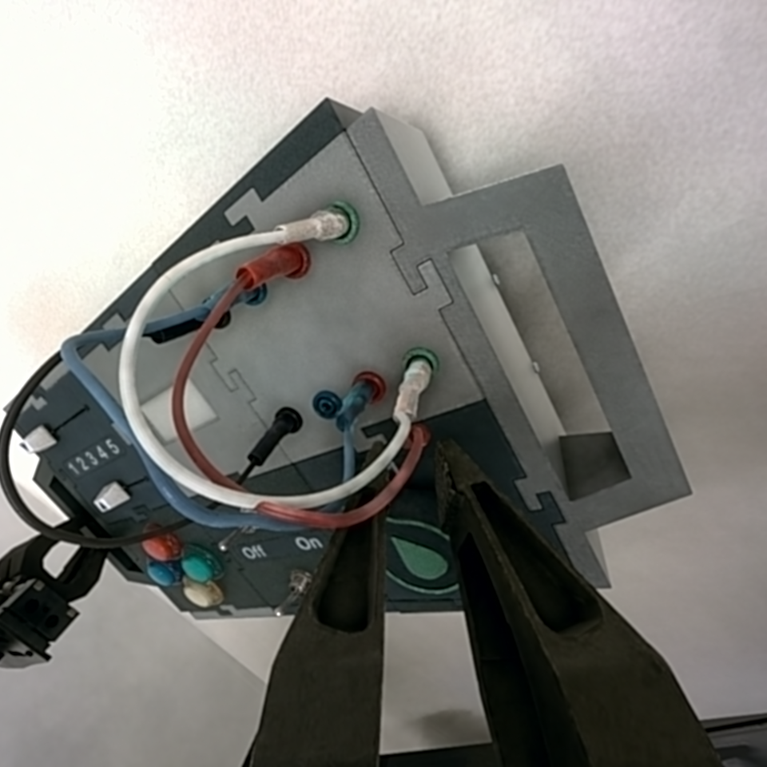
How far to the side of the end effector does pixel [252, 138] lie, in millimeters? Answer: left by 74 millimeters
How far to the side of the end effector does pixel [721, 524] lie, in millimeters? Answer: right by 194 millimeters
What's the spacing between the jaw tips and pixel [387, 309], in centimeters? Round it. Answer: 6 centimeters
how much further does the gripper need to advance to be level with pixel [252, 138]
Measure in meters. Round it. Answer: 0.18 meters
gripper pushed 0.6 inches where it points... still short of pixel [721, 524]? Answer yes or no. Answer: yes
